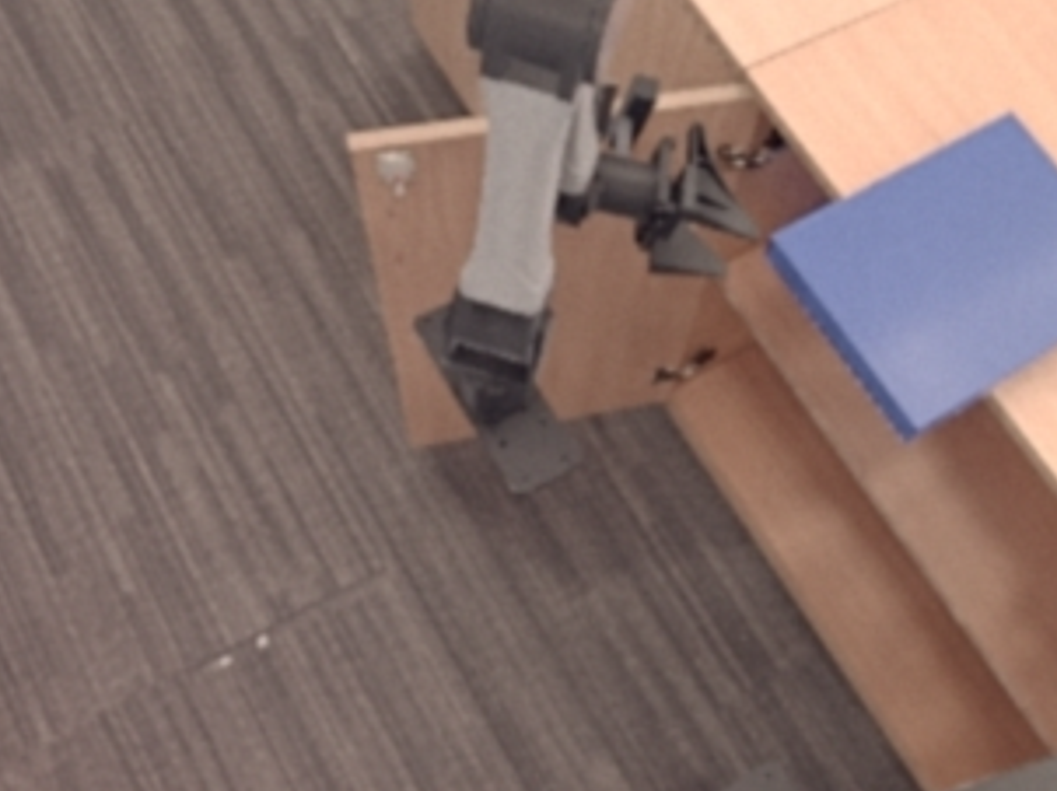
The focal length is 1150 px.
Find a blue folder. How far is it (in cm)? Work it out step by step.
Pixel: (967, 267)
Opposite edges: (897, 168), (1023, 370)
Size in pixels = √((1023 - 897)² + (370 - 168)²) = 238 px
Real size ≈ 24.2 cm
Depth = focal length · real size / size in pixels = 1150 · 24.2 / 238 = 116.9 cm
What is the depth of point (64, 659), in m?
1.759
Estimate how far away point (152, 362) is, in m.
1.957
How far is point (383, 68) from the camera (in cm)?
224.4
